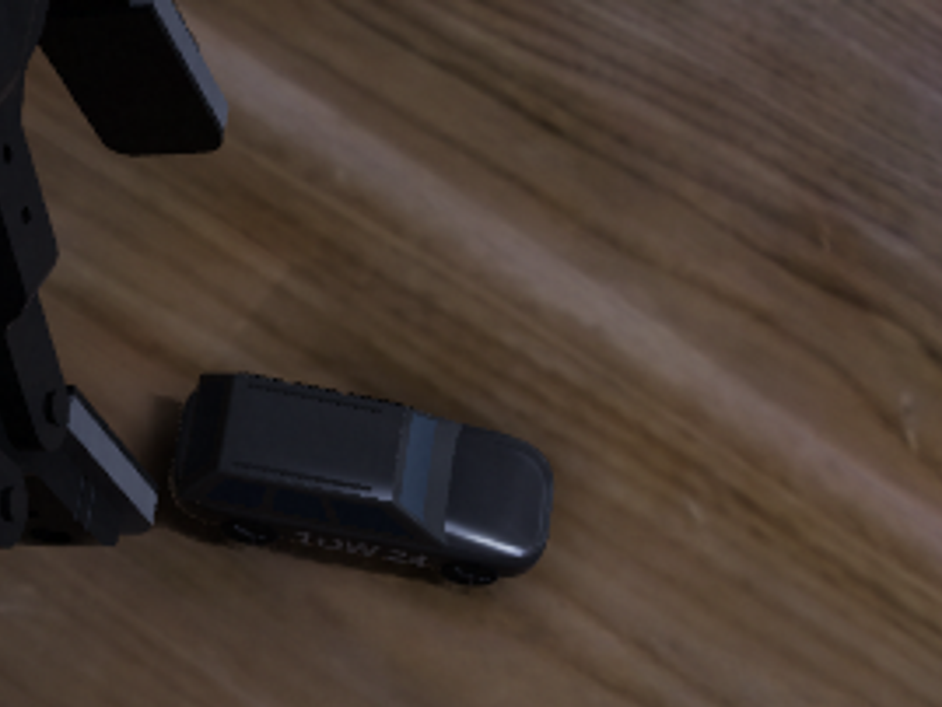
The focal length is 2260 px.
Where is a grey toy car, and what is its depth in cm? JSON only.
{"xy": [456, 491], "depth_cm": 43.4}
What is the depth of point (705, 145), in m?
0.495
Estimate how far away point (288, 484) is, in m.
0.421
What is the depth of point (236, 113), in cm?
47.6
